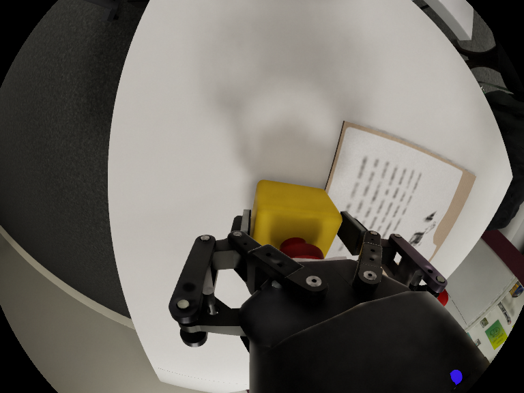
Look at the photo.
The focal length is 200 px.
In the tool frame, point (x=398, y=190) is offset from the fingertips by 13.1 centimeters right, 1.9 centimeters up and 2.3 centimeters forward.
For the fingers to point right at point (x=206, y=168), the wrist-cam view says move up.
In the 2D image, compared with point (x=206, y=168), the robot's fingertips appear lower.
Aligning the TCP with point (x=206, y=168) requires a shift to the left.
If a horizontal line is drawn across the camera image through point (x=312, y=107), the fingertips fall below it.
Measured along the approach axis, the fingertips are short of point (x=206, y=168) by 2.4 centimeters.
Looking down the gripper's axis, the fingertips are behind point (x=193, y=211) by 3.2 centimeters.
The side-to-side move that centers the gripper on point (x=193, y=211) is 10.2 centimeters left.
